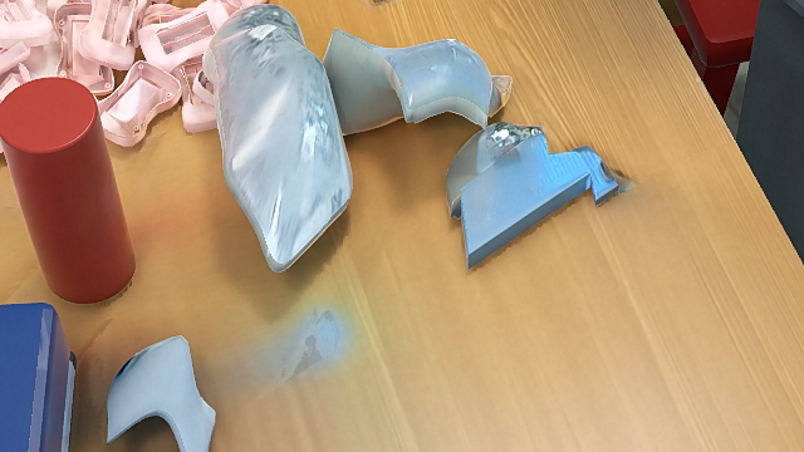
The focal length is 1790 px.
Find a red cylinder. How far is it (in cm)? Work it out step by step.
Position in the image: (69, 245)
Edge pixels: (19, 202), (115, 178)
Size in pixels = sqrt((115 - 19)^2 + (202 - 178)^2) = 99 px
Physical size: about 7.7 cm
Depth = focal length * physical size / size in pixels = 1790 * 7.7 / 99 = 139.2 cm
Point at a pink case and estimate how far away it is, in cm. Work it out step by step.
Position in the image: (97, 45)
Edge pixels: (86, 25), (134, 35)
Size in pixels = sqrt((134 - 86)^2 + (35 - 25)^2) = 49 px
Physical size: about 4.4 cm
Depth = focal length * physical size / size in pixels = 1790 * 4.4 / 49 = 160.7 cm
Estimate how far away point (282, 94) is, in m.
1.500
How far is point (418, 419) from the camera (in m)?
1.418
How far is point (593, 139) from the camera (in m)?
1.585
